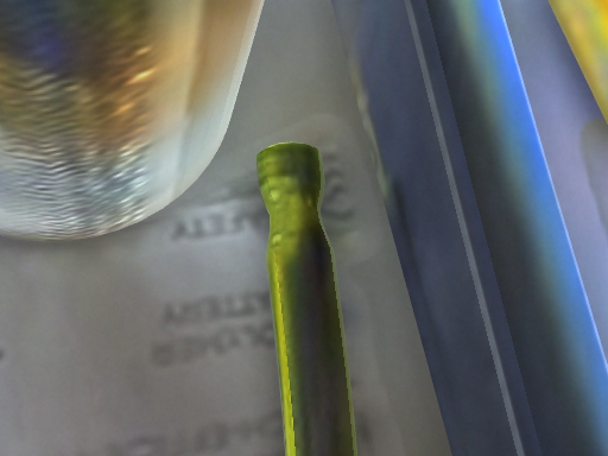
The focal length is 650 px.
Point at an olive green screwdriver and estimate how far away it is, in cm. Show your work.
Pixel: (314, 390)
Opposite edges: (270, 304), (339, 297)
Apparent size = √((339 − 270)² + (304 − 297)²) = 69 px
Actual size ≈ 1.2 cm
Distance from the camera = focal length × actual size ÷ apparent size = 650 × 1.2 ÷ 69 = 11.3 cm
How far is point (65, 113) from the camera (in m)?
0.08
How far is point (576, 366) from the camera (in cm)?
6.1
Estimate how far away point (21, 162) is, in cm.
9.3
